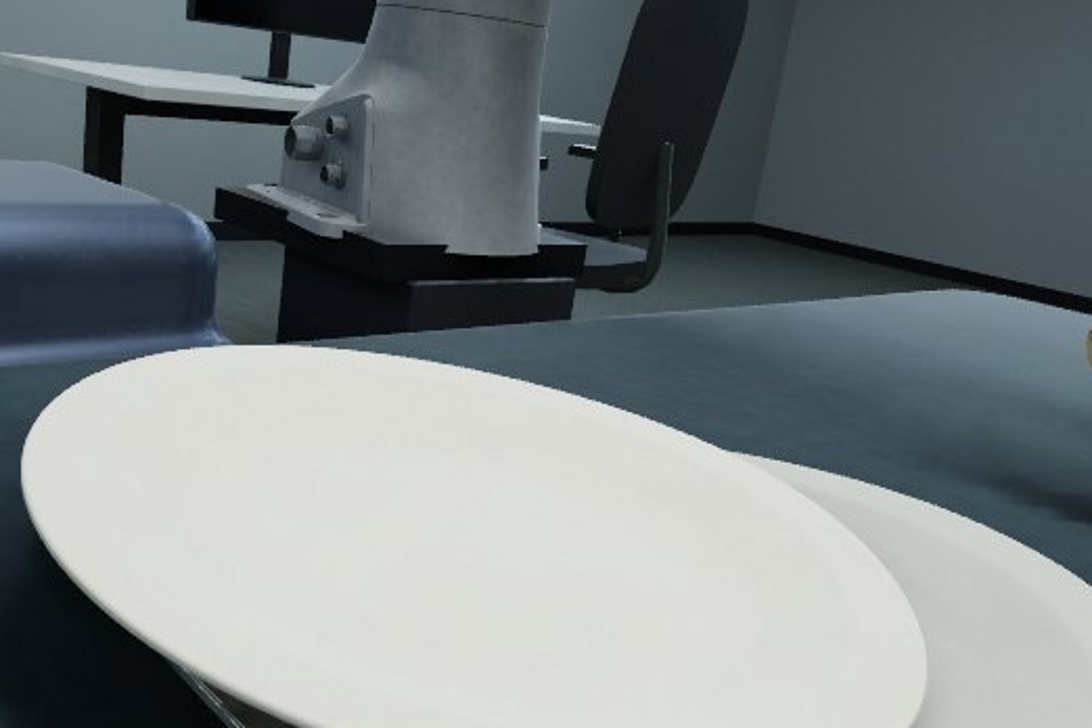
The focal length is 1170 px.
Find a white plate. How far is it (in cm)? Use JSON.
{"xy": [613, 664], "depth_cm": 24.2}
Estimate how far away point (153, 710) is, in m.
0.232
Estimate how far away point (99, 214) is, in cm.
62.0
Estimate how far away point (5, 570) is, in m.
0.280
